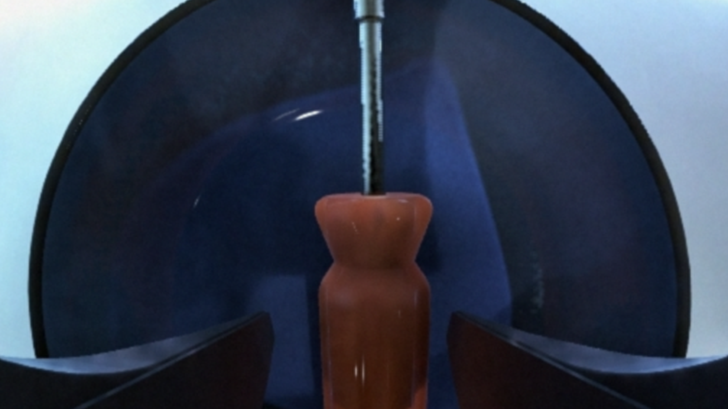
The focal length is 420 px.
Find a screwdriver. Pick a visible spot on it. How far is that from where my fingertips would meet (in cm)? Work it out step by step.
Where the fingertips would meet: pixel (360, 323), depth ≈ 11.4 cm
Screwdriver: pixel (379, 347), depth ≈ 9.9 cm
Ahead = object depth - fingertip depth = 9.9 - 11.4 = -1.5 cm
Right of the fingertips ≈ 0.5 cm
Down from the fingertips ≈ 0.3 cm
Total distance = sqrt(ahead^2 + right^2 + down^2) = sqrt((-1.5)^2 + 0.5^2 + 0.3^2) = 1.6 cm
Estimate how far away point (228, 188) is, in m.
0.143
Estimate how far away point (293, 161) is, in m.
0.146
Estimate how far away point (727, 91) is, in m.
0.168
